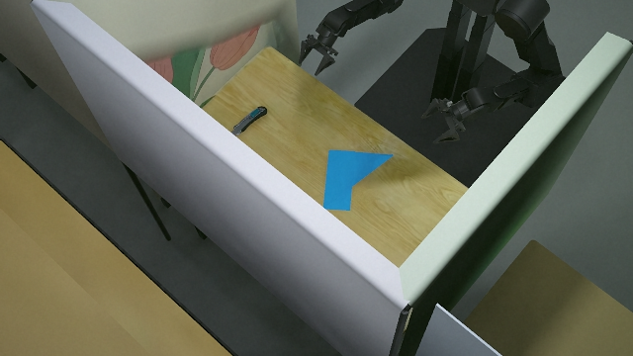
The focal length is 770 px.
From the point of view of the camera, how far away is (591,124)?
10.960ft

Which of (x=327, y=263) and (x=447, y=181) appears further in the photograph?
(x=447, y=181)

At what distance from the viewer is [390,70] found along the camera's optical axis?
320.0cm

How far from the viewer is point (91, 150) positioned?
335.2 centimetres

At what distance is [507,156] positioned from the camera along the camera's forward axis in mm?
1571

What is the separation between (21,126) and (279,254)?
2.05 metres

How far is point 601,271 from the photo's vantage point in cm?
306.0

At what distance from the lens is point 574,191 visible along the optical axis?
3.21 meters

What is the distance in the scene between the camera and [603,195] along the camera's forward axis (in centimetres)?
319.8

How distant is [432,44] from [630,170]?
987mm

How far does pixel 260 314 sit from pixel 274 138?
84.1cm

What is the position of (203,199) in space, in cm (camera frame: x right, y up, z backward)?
(-29.1, -5.5, -197.8)

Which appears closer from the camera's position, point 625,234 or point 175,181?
point 175,181

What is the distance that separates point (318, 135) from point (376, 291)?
1121mm

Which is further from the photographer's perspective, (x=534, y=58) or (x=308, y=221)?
(x=534, y=58)

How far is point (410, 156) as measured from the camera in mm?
2473

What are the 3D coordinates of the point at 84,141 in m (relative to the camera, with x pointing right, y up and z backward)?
(-1.014, 0.158, -3.372)
